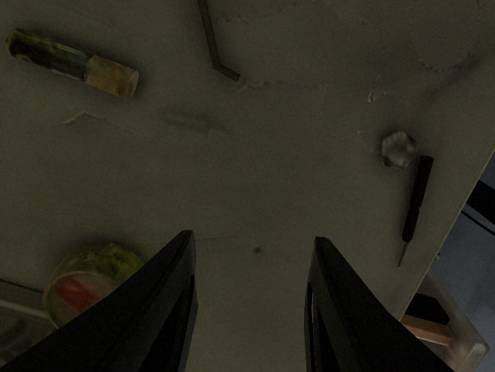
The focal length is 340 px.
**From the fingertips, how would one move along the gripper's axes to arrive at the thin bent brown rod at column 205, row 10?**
Left 1 inch, up 2 inches and forward 4 inches.

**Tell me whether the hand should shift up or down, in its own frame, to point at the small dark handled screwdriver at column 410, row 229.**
In the tool frame, pointing straight at the small dark handled screwdriver at column 410, row 229 requires the gripper to move down.

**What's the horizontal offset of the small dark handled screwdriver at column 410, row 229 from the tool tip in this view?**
Right 3 inches.

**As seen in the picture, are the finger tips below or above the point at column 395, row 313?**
The finger tips appear above the point at column 395, row 313 in the picture.

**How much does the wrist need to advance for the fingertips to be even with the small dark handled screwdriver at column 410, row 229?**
3 inches.

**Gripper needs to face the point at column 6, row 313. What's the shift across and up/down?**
Left 6 inches and down 4 inches.

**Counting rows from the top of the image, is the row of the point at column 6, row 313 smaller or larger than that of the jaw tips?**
The row number is larger for the point at column 6, row 313.

